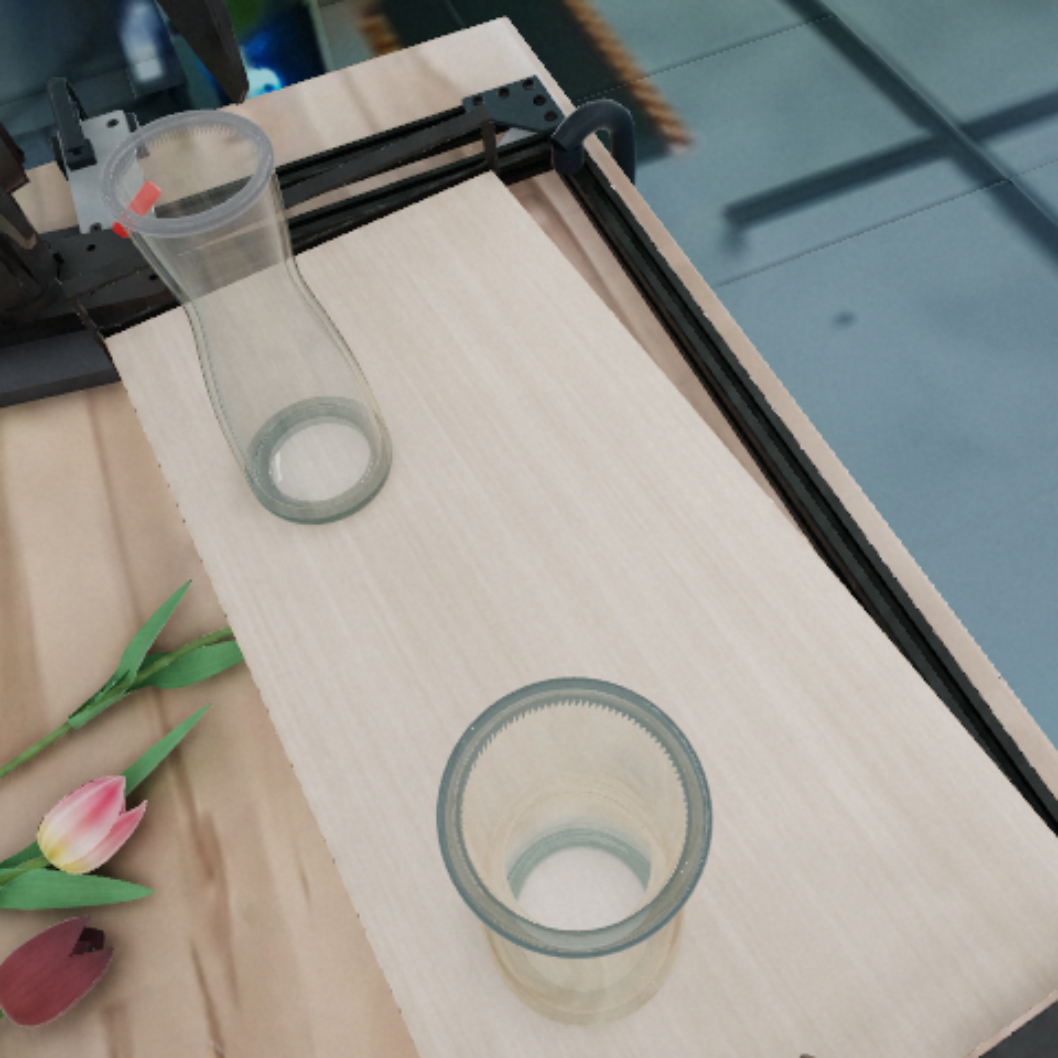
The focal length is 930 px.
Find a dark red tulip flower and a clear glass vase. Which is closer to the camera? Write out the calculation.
Dark red tulip flower: pixel (67, 970), depth ≈ 39.8 cm
Clear glass vase: pixel (210, 254), depth ≈ 24.6 cm
Depths: 24.6 < 39.8
Closer: clear glass vase
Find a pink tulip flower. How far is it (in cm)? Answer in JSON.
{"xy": [87, 829], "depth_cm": 42.4}
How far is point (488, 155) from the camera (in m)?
0.448
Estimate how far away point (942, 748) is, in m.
0.301
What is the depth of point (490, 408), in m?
0.381
